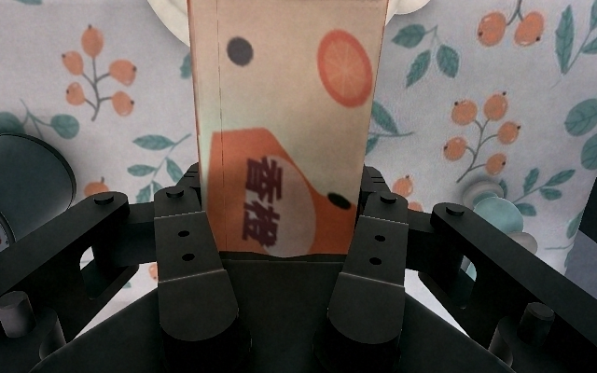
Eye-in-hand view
Along the camera's viewing axis, pixel (x=352, y=113) is 10 centimetres out.
The distance from the camera to pixel (x=44, y=1) is 26 centimetres.
The estimated depth of pixel (x=343, y=235) from the camera is 12 centimetres.
Of pixel (x=188, y=76) and pixel (x=21, y=360), the one farther from the camera is pixel (x=188, y=76).
The camera depth at pixel (x=523, y=356) is 7 centimetres.
In camera coordinates, pixel (x=255, y=294) has a depth of 8 centimetres.
A string stretched from pixel (x=188, y=76) to pixel (x=21, y=360) would measure 25 centimetres.
